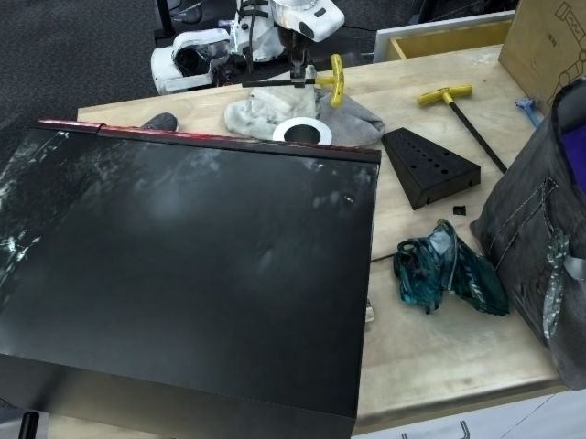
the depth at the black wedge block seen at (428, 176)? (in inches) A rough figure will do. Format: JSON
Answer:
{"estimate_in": 36}
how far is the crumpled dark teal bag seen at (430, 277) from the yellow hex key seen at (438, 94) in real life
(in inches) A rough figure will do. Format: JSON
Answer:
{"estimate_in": 19}
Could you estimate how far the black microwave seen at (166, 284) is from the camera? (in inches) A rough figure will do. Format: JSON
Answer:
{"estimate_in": 20}
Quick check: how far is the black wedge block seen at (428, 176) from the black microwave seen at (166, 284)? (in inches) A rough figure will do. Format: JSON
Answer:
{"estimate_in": 23}
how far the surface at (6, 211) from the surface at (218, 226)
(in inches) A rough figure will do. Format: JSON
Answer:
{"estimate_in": 10}
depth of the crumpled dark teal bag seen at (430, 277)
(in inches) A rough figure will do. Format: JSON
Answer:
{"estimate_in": 31}
